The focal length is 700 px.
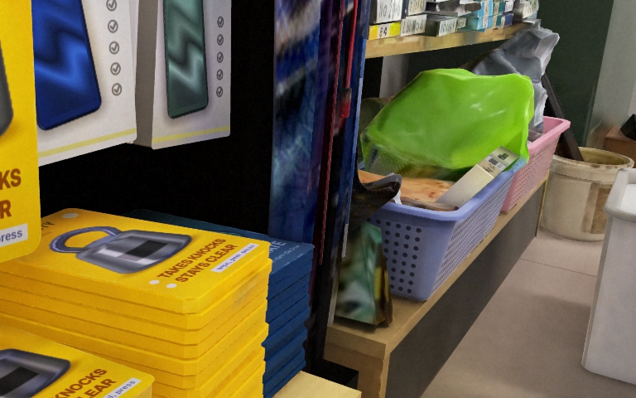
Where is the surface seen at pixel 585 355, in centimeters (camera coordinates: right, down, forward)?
(38.3, 22.3, 99.8)

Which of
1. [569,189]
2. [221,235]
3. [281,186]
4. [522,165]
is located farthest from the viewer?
[569,189]

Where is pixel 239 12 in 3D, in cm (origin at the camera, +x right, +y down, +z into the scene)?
(-6.7, -16.0, 60.0)

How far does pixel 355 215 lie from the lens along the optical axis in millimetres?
709

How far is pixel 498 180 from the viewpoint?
0.887 meters

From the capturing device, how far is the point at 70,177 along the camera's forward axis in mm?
746

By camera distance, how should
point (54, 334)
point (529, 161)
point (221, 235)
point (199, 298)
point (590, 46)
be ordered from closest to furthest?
point (199, 298) → point (54, 334) → point (221, 235) → point (529, 161) → point (590, 46)

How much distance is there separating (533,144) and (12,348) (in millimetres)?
889

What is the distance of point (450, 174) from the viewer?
0.932 meters

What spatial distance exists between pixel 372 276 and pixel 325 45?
0.260 meters

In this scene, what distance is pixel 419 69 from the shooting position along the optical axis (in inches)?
71.72

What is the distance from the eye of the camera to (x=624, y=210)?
1016 mm

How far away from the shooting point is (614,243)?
36.83 inches

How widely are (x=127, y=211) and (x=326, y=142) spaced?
23.3 cm

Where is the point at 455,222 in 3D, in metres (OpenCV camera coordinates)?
(0.148, 0.026, 0.756)

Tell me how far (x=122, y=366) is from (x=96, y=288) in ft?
0.171

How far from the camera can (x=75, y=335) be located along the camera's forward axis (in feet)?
1.526

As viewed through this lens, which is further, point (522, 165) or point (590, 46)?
point (590, 46)

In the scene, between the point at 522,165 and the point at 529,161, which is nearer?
the point at 522,165

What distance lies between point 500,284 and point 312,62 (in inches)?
31.91

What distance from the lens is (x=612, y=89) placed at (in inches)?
76.97

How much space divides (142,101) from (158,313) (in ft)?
0.578

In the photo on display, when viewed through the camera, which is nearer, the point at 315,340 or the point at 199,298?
the point at 199,298
